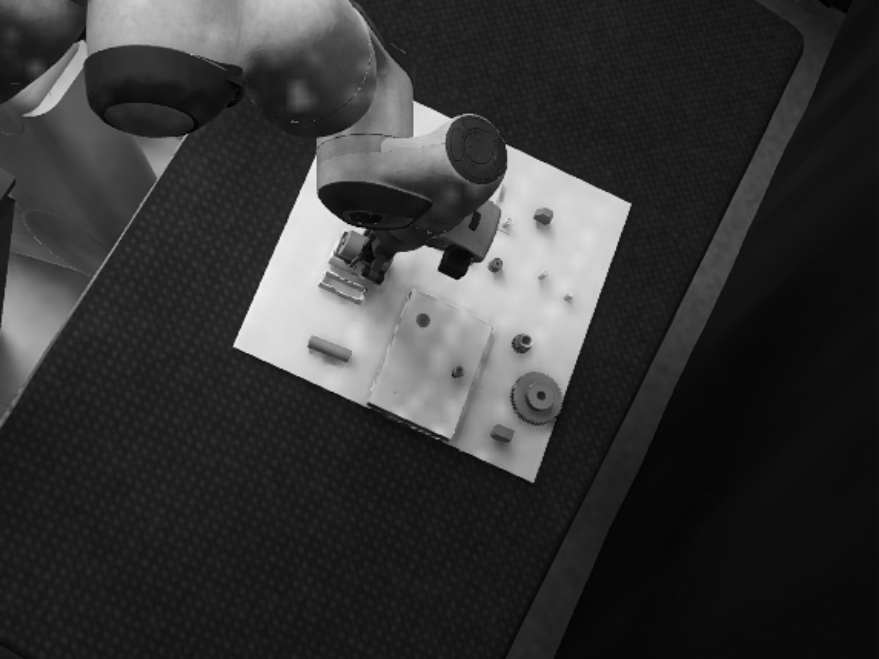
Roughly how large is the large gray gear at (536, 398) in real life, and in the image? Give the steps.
Real size ≈ 6.2 cm
Endpoints: (521, 376), (551, 420)
Size in pixels = √((551 - 521)² + (420 - 376)²) = 53 px
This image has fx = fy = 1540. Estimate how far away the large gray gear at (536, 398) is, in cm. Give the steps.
Distance from the camera = focal length × real size / size in pixels = 1540 × 6.2 / 53 = 180.2 cm
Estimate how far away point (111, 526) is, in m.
1.673
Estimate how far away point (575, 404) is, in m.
1.825
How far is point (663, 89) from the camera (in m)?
1.966
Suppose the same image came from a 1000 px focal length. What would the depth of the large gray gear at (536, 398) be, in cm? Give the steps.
Distance from the camera = focal length × real size / size in pixels = 1000 × 6.2 / 53 = 117.0 cm
